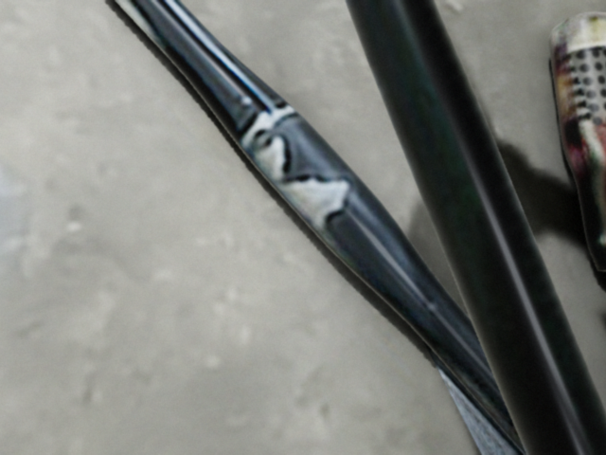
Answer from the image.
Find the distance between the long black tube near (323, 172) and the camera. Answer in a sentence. The depth of the long black tube near (323, 172) is 0.261 m.
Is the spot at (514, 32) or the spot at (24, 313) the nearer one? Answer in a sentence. In the comparison between the spot at (514, 32) and the spot at (24, 313), the closer to the camera is the spot at (24, 313).
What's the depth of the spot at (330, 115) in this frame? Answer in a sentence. The spot at (330, 115) is at a depth of 0.301 m.
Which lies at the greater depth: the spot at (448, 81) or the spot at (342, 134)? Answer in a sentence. Between the spot at (448, 81) and the spot at (342, 134), the object deeper in the scene is the spot at (342, 134).
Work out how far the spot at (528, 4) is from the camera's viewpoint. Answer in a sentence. In camera coordinates, the spot at (528, 4) has a depth of 0.338 m.
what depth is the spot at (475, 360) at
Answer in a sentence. From the look of it, the spot at (475, 360) is 0.259 m from the camera.
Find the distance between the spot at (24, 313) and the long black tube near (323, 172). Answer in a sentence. The direct distance between the spot at (24, 313) and the long black tube near (323, 172) works out to 0.134 m.
